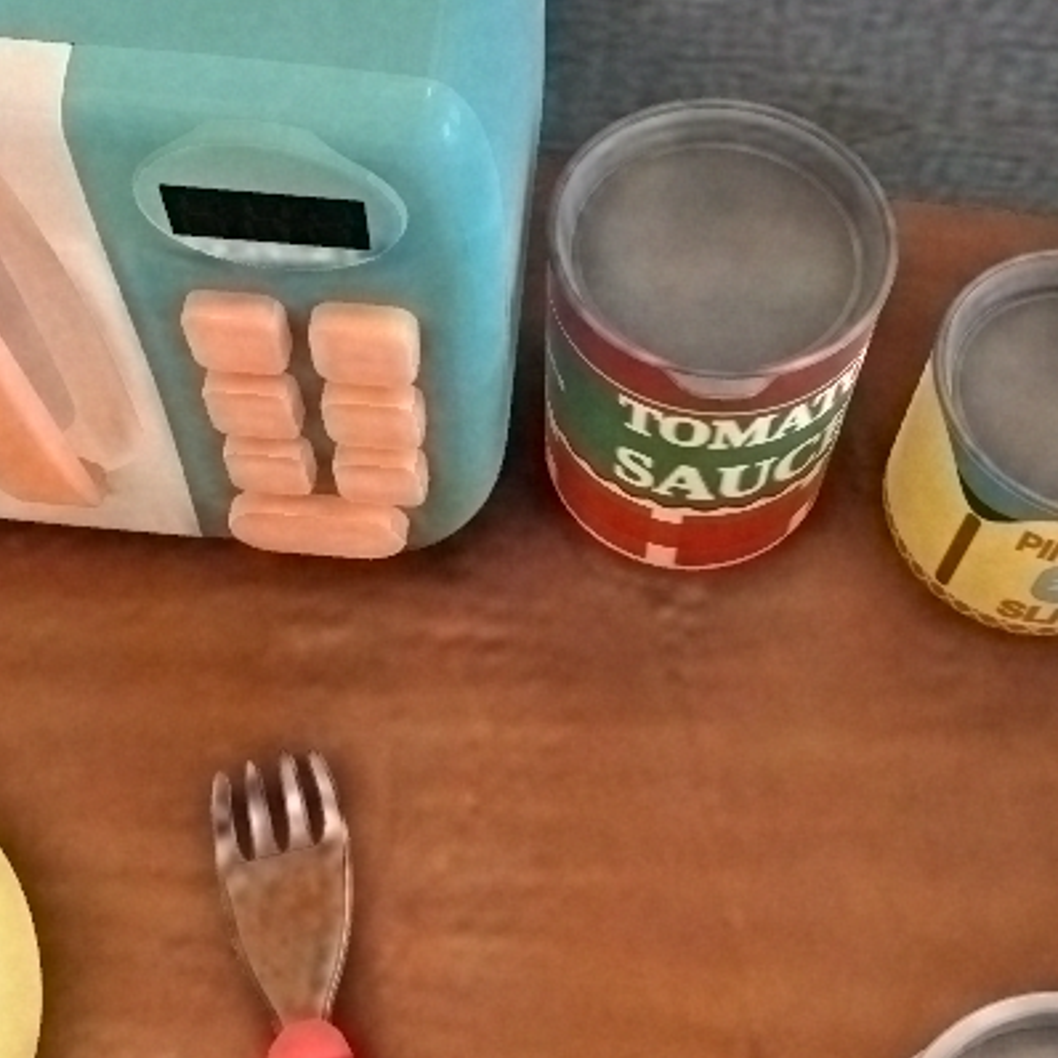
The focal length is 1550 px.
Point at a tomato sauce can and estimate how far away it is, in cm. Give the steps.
Position in the image: (623, 442)
Edges: (545, 403), (831, 452)
Size in pixels = √((831 - 545)² + (452 - 403)²) = 290 px
True size ≈ 6.0 cm
Distance from the camera = focal length · true size / size in pixels = 1550 · 6.0 / 290 = 32.1 cm
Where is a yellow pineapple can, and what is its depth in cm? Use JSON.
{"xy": [1016, 583], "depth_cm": 31.9}
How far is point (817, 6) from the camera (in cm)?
35.6
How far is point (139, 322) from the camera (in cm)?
25.9
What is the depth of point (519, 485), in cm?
35.2
